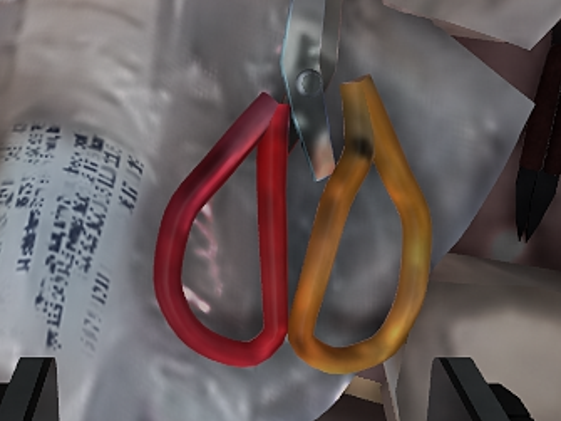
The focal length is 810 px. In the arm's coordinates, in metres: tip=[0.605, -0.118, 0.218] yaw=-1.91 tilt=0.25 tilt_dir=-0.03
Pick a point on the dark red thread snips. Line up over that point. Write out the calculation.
Dark red thread snips: pixel (556, 88)
Going straight down, the gripper lands at: (251, 264)
Offset right in the picture ≈ 0.135 m
Offset up in the picture ≈ 0.067 m
Picture right, in the arm's axes = (cos(yaw), sin(yaw)) = (cos(-1.91), sin(-1.91)) = (-0.333, -0.943)
Picture up, in the arm's axes = (-sin(yaw), cos(yaw)) = (0.943, -0.333)
Move = offset right × picture right + offset up × picture up = 0.135 × (-0.333, -0.943) + 0.067 × (0.943, -0.333) = (0.018, -0.150) m
Target = tip + move = (0.605, -0.118) + (0.018, -0.150) = (0.623, -0.268) m
Length of the move = √(0.018² + (-0.150)²) = 0.151 m
Already lined up (within 0.02 m)? 0.151 ≥ 0.02, so no
